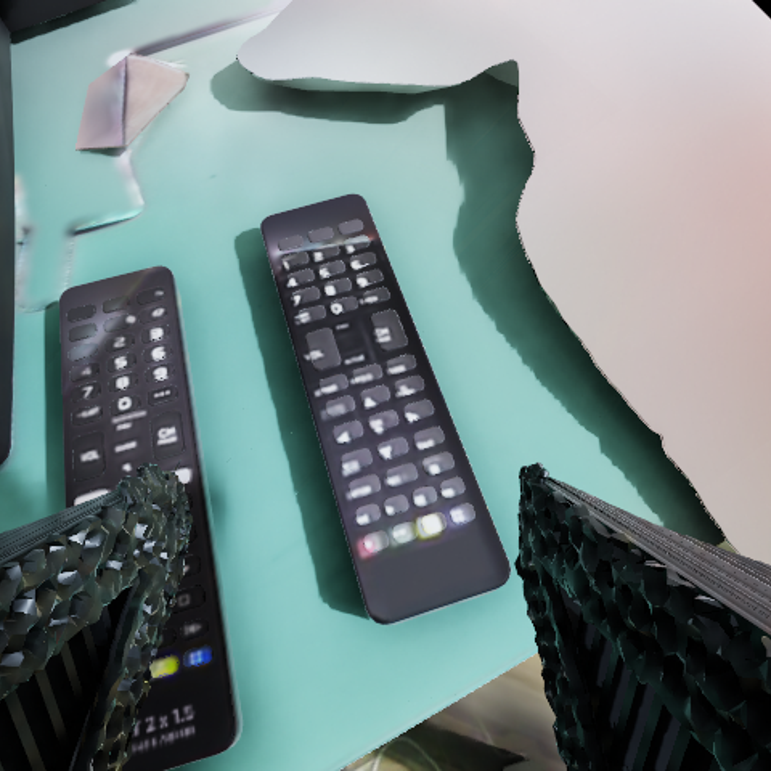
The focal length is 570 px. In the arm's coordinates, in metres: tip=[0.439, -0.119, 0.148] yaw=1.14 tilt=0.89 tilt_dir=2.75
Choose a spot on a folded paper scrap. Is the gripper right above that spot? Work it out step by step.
Folded paper scrap: pixel (135, 81)
Where the gripper would land: (372, 565)
Gap right in the picture ≈ -0.126 m
Gap up in the picture ≈ 0.252 m
Picture right, in the arm's axes = (cos(yaw), sin(yaw)) = (cos(1.14), sin(1.14)) = (0.418, 0.909)
Picture up, in the arm's axes = (-sin(yaw), cos(yaw)) = (-0.909, 0.418)
Move = gap right × picture right + gap up × picture up = -0.126 × (0.418, 0.909) + 0.252 × (-0.909, 0.418) = (-0.282, -0.009) m
New position = tip + move = (0.439, -0.119) + (-0.282, -0.009) = (0.157, -0.128) m
Distance to move = √((-0.282)² + (-0.009)²) = 0.282 m
Lined up (within 0.02 m)? 0.282 ≥ 0.02, so no
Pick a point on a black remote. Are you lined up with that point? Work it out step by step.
Black remote: pixel (365, 423)
Where the gripper would land: (372, 565)
Gap right in the picture ≈ -0.003 m
Gap up in the picture ≈ 0.046 m
Picture right, in the arm's axes = (cos(yaw), sin(yaw)) = (cos(1.14), sin(1.14)) = (0.418, 0.909)
Picture up, in the arm's axes = (-sin(yaw), cos(yaw)) = (-0.909, 0.418)
Move = gap right × picture right + gap up × picture up = -0.003 × (0.418, 0.909) + 0.046 × (-0.909, 0.418) = (-0.043, 0.017) m
New position = tip + move = (0.439, -0.119) + (-0.043, 0.017) = (0.396, -0.102) m
Distance to move = √((-0.043)² + 0.017²) = 0.046 m
Lined up (within 0.02 m)? 0.046 ≥ 0.02, so no
